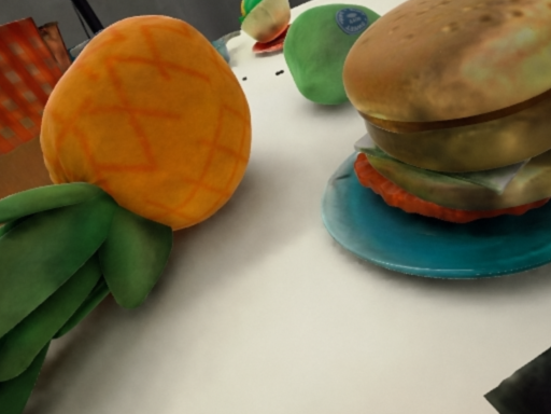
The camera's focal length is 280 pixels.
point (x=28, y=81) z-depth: 0.173m
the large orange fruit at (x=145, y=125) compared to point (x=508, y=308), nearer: point (x=508, y=308)
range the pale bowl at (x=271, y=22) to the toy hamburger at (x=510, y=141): 0.422m
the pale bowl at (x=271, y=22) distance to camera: 0.413m
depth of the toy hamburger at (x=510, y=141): 0.069m
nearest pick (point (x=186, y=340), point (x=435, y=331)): point (x=435, y=331)
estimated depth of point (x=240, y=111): 0.140m
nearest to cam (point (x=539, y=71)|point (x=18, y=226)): point (x=539, y=71)
